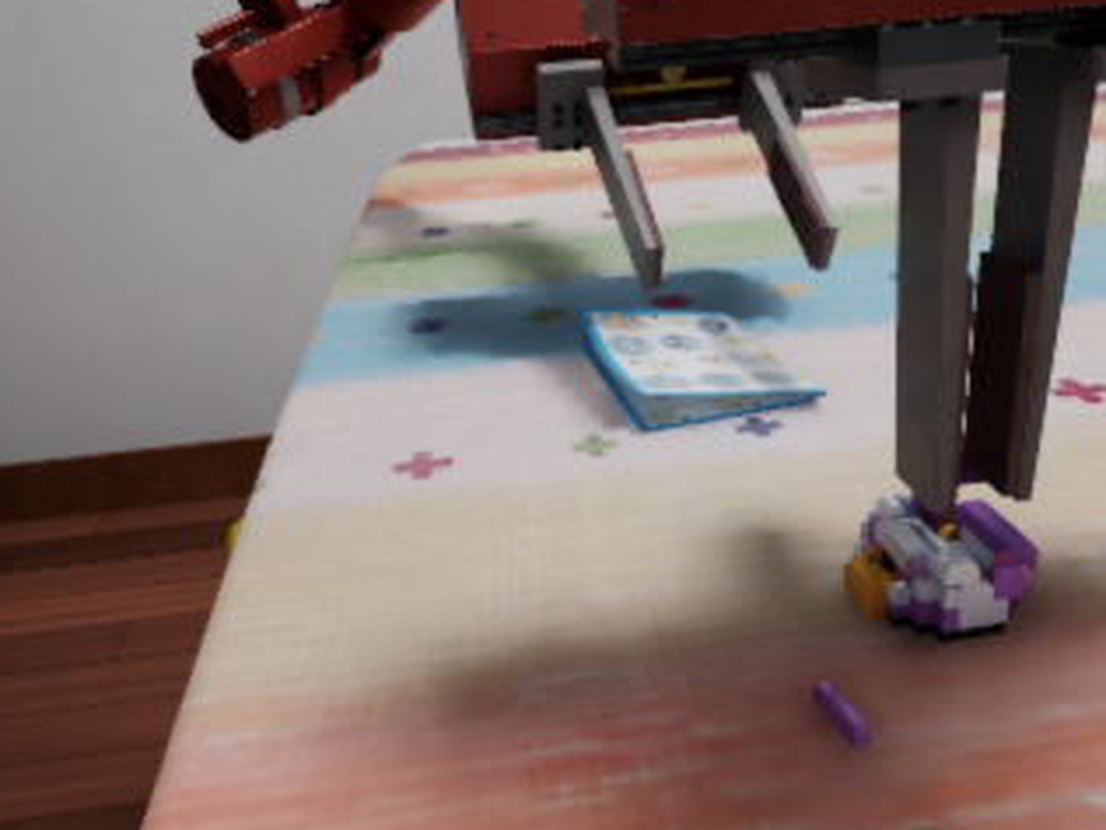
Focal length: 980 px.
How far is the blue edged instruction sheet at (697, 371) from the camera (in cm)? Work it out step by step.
Physical size ~ 7.9 cm
Edge pixels: (595, 371), (790, 371)
Size in pixels = 790 - 595 = 195 px
Depth = focal length * physical size / size in pixels = 980 * 7.9 / 195 = 39.7 cm
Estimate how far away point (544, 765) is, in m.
0.205
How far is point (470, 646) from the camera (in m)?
0.243
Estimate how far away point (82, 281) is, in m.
1.754
